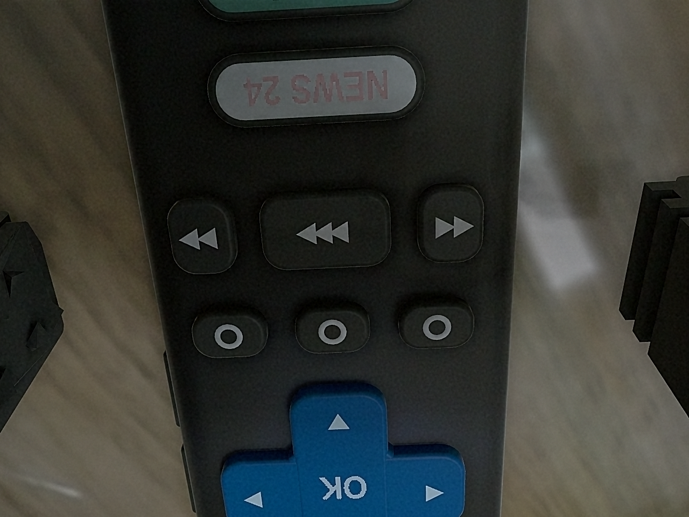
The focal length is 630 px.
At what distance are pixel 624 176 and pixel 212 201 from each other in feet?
0.18

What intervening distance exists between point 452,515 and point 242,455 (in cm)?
2.6

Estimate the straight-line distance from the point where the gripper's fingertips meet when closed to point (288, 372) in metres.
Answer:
0.01

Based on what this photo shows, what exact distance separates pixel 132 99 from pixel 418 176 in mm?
28

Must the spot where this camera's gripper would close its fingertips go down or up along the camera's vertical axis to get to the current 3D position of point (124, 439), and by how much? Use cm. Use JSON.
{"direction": "down", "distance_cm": 2.8}

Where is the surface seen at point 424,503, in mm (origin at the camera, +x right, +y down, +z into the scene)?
(10, 29, 76)

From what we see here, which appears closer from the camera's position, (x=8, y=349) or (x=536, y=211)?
(x=8, y=349)

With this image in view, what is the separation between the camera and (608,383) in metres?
0.10

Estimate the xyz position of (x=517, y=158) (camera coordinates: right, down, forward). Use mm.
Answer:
(17, -10, 63)

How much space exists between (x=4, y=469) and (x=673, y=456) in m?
0.11

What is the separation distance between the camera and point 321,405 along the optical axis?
0.07 metres

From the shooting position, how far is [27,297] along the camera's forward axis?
66 mm

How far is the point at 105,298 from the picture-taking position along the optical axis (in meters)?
0.09

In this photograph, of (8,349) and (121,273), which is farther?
(121,273)

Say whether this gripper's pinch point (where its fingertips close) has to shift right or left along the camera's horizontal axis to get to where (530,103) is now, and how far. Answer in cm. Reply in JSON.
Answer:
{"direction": "right", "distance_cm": 2.4}

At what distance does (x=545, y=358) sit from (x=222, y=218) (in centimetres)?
5.5

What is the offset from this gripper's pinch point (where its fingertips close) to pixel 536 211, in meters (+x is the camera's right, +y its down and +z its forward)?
(0.026, -0.007, 0.014)

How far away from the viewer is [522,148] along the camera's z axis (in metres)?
0.08

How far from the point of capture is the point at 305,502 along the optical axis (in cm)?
7.6

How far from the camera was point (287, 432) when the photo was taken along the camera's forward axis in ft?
0.24

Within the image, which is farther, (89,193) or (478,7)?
(89,193)

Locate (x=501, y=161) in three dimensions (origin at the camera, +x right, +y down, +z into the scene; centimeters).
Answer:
(1.5, -0.9, 6.2)

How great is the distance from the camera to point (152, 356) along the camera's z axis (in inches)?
3.70

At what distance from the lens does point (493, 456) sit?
0.250ft
